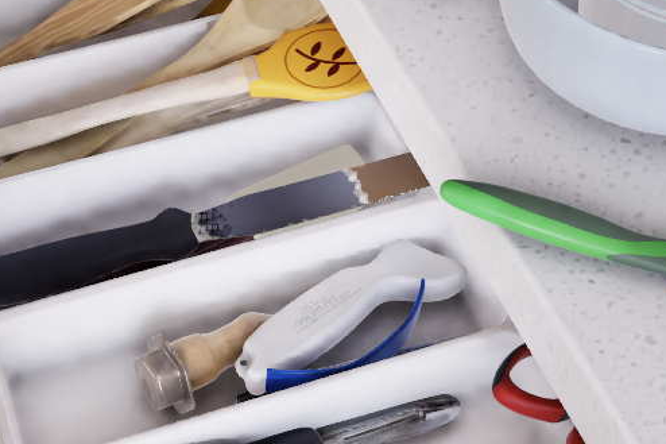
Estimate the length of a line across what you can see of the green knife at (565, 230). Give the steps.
Actual size ≈ 1.9 cm
Edges: (561, 246), (572, 206)
Size in the image = √((572 − 561)² + (246 − 206)²) = 41 px
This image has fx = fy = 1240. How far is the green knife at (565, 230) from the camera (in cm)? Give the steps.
Depth = focal length × actual size ÷ size in the image = 1240 × 1.9 ÷ 41 = 57.5 cm
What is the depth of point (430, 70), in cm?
60.7
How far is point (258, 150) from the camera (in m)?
0.76
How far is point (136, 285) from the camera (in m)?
0.68
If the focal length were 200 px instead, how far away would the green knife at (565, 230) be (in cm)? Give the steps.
Depth = focal length × actual size ÷ size in the image = 200 × 1.9 ÷ 41 = 9.3 cm
